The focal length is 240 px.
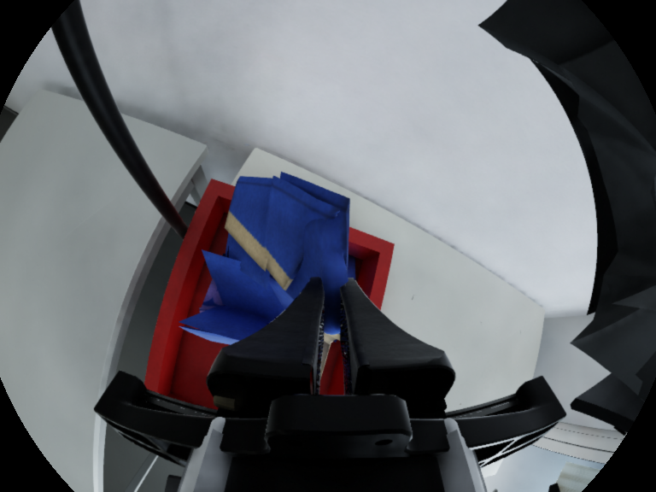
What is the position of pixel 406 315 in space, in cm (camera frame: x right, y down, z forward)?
(14.7, 13.1, 42.8)

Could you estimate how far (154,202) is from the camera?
0.20m

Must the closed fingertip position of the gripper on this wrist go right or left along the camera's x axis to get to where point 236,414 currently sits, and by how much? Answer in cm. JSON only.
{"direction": "left", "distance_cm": 2.7}

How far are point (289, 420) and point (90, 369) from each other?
50.4 centimetres

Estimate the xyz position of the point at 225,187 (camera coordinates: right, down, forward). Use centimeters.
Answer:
(-14.7, -8.4, 32.1)

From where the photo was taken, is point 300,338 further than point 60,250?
No

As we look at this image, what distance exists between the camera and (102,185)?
0.31 metres

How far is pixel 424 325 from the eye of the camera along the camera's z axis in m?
0.43

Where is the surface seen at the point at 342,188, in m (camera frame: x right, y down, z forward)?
(0.027, -0.109, 0.451)

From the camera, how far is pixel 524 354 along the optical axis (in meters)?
0.51

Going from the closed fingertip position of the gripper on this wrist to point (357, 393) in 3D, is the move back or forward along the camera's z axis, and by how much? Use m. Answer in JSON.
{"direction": "back", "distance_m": 0.069}

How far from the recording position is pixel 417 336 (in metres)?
0.42

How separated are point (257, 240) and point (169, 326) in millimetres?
205

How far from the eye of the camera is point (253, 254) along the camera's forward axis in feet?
0.60

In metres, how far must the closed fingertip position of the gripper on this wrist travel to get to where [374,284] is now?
0.24

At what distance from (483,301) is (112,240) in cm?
78.0

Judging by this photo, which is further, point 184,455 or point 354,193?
point 354,193

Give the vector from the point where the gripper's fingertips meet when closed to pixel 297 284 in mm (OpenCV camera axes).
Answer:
(-22, 0, 37)

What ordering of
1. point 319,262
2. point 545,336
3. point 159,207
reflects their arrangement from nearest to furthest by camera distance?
1. point 319,262
2. point 159,207
3. point 545,336

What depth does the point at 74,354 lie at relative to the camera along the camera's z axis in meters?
0.23

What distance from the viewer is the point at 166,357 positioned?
0.26m

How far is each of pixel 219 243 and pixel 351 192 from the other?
0.26 meters

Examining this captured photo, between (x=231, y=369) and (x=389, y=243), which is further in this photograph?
(x=389, y=243)

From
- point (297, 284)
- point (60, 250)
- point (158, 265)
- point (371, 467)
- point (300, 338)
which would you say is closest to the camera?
point (371, 467)

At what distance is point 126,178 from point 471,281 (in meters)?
0.75

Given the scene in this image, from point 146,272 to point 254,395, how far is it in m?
0.44

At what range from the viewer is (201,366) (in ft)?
1.03
